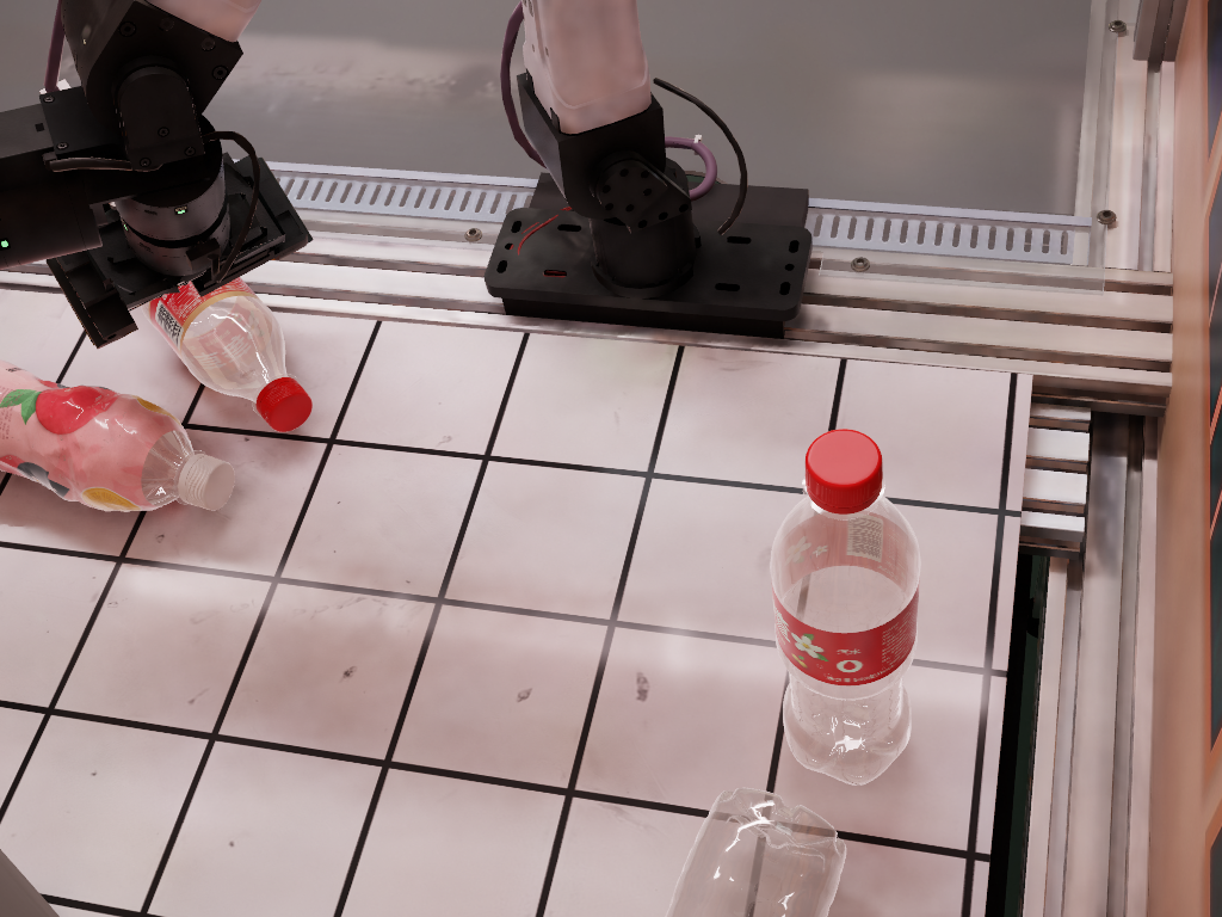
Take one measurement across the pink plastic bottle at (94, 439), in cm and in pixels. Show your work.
Physical span ≈ 6.8 cm
Edges: (78, 501), (108, 389)
Span in pixels = √((108 − 78)² + (501 − 389)²) = 116 px
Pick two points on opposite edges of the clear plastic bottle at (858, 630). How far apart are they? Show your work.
Physical span ≈ 6.2 cm
Edges: (774, 629), (917, 631)
Span in pixels = √((917 − 774)² + (631 − 629)²) = 143 px
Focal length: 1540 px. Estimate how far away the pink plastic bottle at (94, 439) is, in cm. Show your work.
Depth = focal length × physical span ÷ span in pixels = 1540 × 6.8 ÷ 116 = 90.3 cm
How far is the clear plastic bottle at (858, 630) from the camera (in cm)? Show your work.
Depth = focal length × physical span ÷ span in pixels = 1540 × 6.2 ÷ 143 = 66.8 cm
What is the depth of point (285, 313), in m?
1.013
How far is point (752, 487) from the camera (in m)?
0.883
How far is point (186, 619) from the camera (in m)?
0.879
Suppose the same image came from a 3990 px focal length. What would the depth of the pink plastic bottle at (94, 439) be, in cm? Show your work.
Depth = focal length × physical span ÷ span in pixels = 3990 × 6.8 ÷ 116 = 233.9 cm
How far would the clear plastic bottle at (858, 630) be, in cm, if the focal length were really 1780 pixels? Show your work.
Depth = focal length × physical span ÷ span in pixels = 1780 × 6.2 ÷ 143 = 77.2 cm
